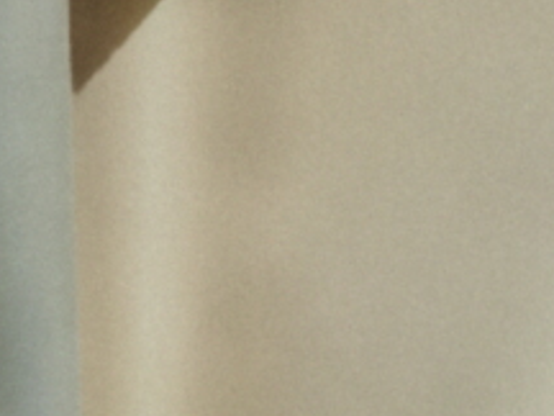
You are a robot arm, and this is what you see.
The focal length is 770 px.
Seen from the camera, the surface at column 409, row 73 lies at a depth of 66 millimetres.
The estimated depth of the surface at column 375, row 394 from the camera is 79 millimetres.
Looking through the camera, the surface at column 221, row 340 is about 86 millimetres away.
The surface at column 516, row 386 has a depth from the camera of 71 millimetres.
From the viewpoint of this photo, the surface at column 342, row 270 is 75 millimetres away.
